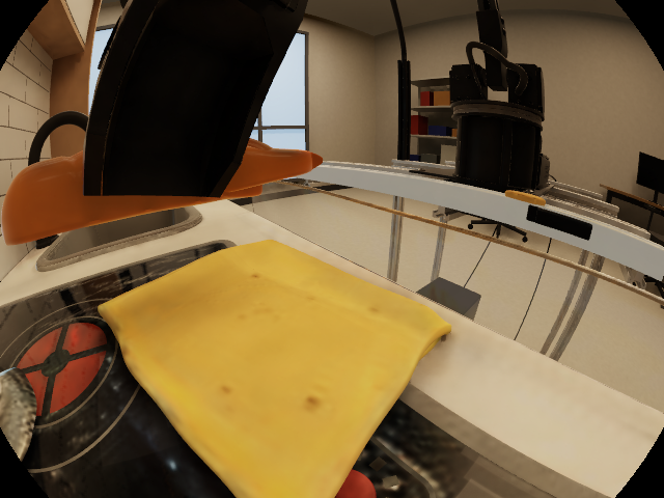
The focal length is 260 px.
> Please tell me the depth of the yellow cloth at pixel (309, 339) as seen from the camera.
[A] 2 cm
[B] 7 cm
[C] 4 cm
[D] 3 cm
[B]
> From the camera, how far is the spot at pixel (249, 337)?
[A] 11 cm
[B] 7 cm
[B]
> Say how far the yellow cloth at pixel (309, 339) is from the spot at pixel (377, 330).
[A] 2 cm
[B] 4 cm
[A]
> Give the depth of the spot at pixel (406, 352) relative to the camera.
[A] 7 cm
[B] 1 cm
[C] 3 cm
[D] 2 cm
[A]
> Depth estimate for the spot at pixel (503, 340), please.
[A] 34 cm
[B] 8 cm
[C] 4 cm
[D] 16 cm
[B]
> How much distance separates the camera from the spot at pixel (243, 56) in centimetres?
3 cm
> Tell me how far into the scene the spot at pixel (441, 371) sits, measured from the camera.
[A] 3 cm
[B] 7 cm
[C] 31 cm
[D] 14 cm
[B]
